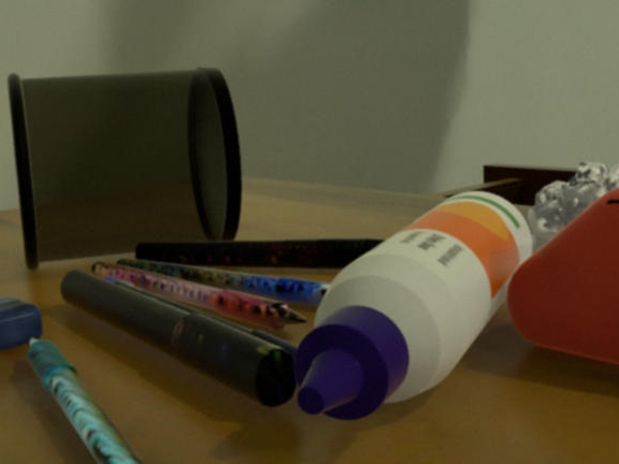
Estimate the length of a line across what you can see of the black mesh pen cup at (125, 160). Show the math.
Physical size ≈ 9.4 cm
Endpoints: (16, 172), (239, 149)
Apparent size = √((239 - 16)² + (172 - 149)²) = 224 px
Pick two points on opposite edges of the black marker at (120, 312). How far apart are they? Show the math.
Physical size ≈ 1.3 cm
Endpoints: (115, 327), (130, 290)
Apparent size = √((130 - 115)² + (327 - 290)²) = 40 px
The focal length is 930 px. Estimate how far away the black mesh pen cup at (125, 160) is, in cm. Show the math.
Distance from the camera = focal length · physical size / apparent size = 930 · 9.4 / 224 = 39.0 cm
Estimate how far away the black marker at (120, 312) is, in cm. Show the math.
Distance from the camera = focal length · physical size / apparent size = 930 · 1.3 / 40 = 30.2 cm
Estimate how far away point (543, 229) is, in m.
0.336
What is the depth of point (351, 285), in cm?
22.1
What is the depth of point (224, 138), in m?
0.399
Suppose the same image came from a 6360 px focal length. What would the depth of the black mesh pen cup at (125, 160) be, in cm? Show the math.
Distance from the camera = focal length · physical size / apparent size = 6360 · 9.4 / 224 = 266.9 cm
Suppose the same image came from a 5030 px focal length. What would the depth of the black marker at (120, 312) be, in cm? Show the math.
Distance from the camera = focal length · physical size / apparent size = 5030 · 1.3 / 40 = 163.5 cm
